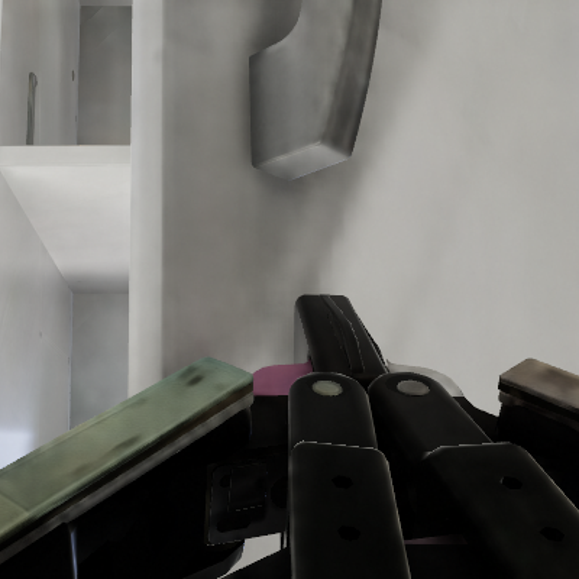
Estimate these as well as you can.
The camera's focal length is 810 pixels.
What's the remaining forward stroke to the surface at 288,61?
about 25 mm
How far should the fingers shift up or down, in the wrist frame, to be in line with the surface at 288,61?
52 mm up
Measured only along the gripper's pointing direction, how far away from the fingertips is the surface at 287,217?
about 21 mm
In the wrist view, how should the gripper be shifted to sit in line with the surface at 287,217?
5 mm left; 19 mm up
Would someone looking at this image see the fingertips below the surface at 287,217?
yes
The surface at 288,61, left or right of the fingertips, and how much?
6 mm left
